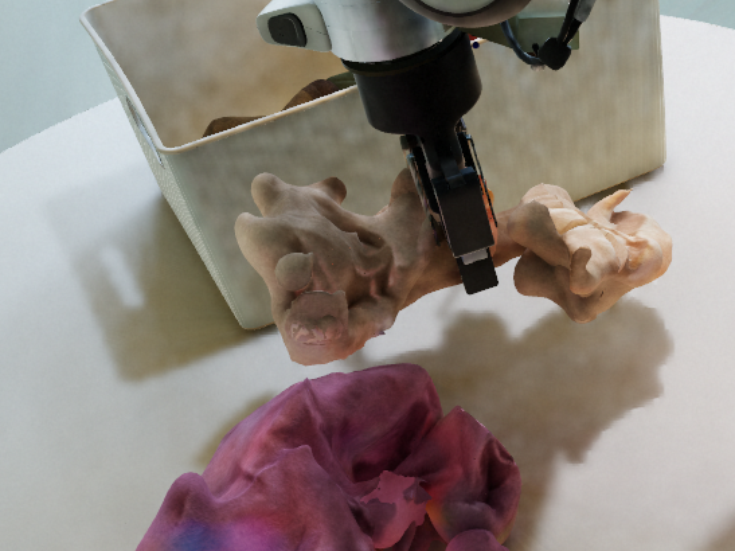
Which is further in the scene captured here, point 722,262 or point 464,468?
point 722,262

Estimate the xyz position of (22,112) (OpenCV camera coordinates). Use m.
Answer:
(-0.415, -0.196, 2.921)

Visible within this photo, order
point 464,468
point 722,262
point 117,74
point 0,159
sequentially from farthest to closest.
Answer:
point 0,159, point 117,74, point 722,262, point 464,468

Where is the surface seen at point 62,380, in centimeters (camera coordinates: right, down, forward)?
(-21.9, 7.6, 174.4)

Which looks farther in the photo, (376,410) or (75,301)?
(75,301)

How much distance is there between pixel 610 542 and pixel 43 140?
2.661ft

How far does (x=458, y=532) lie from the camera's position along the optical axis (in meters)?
1.45

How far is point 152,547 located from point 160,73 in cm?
62.3

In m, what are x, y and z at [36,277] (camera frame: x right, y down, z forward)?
(-0.256, 0.002, 1.881)

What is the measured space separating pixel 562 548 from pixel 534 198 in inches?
10.41

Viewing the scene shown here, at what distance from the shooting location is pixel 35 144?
207.7cm

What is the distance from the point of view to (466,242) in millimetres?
1505

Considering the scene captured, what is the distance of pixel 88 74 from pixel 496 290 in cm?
151.1

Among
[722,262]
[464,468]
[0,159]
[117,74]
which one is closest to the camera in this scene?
[464,468]

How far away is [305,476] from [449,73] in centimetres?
26.4

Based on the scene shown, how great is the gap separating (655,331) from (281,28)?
0.33 meters

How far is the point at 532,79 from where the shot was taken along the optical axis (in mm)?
1714

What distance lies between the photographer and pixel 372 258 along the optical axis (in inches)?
60.69

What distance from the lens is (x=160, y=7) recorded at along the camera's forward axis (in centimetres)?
190.3

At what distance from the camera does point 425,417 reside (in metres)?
1.49

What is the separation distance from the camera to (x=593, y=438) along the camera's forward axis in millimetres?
1533

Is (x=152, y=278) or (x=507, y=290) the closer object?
(x=507, y=290)

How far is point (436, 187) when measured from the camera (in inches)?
58.16
